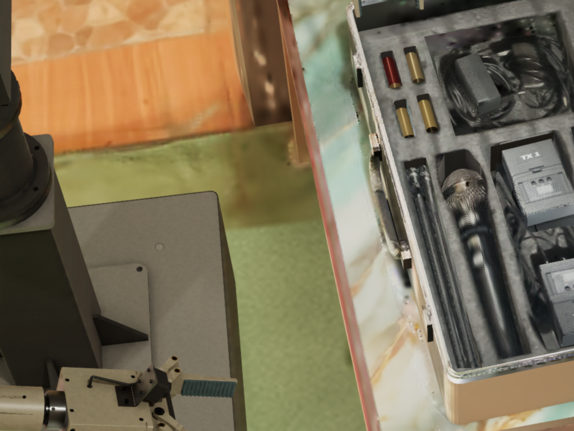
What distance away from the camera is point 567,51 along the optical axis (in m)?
2.022

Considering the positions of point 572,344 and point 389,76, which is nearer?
point 572,344

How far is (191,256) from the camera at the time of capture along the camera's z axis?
2538 millimetres

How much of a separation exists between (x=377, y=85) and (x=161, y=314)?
0.633m

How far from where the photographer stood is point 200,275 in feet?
8.263

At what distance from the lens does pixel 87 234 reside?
257.6cm

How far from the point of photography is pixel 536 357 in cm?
172.8

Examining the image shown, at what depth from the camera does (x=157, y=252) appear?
8.357 ft

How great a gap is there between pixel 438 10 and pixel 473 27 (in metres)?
0.045

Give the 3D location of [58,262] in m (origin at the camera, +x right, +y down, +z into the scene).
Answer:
(-0.283, 0.058, 2.175)

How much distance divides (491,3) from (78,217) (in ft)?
2.660

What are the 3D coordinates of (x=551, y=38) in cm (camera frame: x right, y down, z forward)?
(30.9, -20.7, 206.0)

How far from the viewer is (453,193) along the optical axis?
1.904 m

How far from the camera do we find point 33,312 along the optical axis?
2263 millimetres

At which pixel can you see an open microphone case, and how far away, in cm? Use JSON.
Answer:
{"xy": [512, 378], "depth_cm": 174.6}

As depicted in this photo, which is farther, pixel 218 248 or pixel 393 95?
pixel 218 248

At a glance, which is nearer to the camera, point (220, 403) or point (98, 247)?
point (220, 403)

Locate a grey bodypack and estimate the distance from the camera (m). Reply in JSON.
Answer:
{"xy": [546, 197], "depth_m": 1.903}

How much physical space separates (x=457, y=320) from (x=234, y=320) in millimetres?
852

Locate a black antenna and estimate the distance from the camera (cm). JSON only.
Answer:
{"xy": [413, 187], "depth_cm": 192.0}

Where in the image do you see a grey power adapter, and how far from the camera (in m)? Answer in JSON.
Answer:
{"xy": [485, 97], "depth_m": 1.971}
